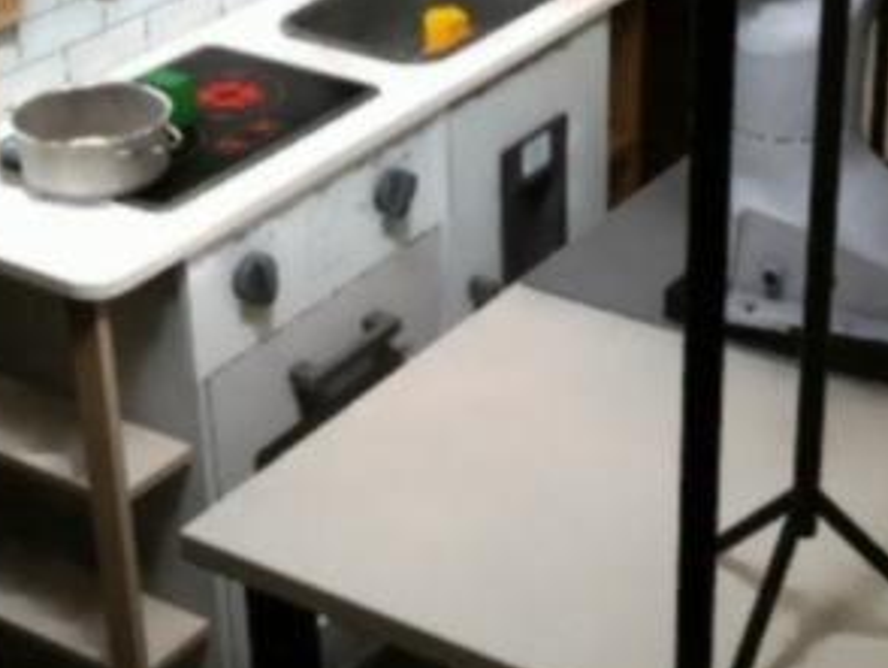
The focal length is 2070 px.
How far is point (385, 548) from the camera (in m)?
1.375
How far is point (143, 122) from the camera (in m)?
1.627
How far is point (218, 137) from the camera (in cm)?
165.5
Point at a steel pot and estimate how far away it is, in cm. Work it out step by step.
Position in the image: (64, 128)
Edge pixels: (21, 159), (168, 119)
Size in the image = √((168 − 21)² + (159 − 119)²) = 152 px
Physical size ≈ 11.2 cm
Distance from the camera = focal length × physical size / size in the image = 2070 × 11.2 / 152 = 152.5 cm
